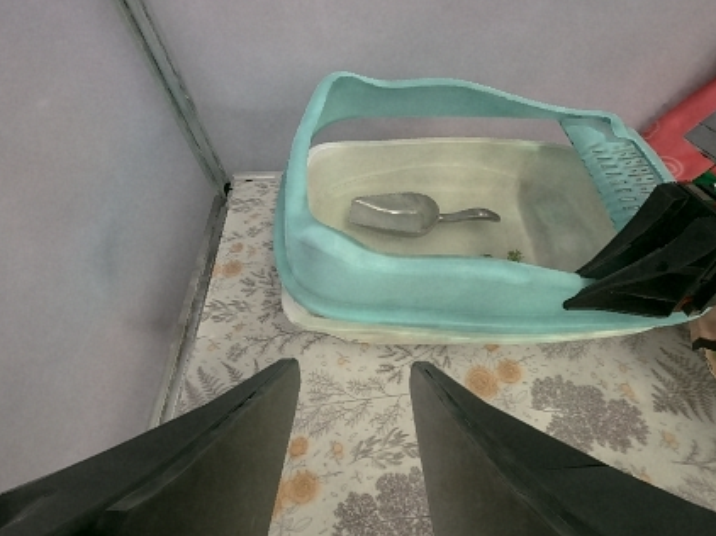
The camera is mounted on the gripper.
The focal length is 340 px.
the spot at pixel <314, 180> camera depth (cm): 54.1
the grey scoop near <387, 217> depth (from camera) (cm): 56.2
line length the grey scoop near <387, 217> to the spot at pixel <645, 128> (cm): 49.6
